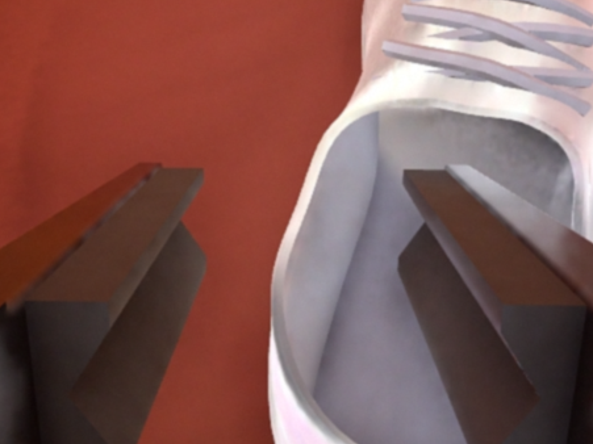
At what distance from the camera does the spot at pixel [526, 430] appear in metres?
0.063m
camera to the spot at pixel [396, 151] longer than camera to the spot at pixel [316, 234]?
yep
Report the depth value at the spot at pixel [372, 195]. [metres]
0.151m
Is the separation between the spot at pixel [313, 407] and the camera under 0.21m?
yep
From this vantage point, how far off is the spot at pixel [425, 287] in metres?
0.102m
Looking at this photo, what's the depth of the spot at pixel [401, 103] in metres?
0.112m
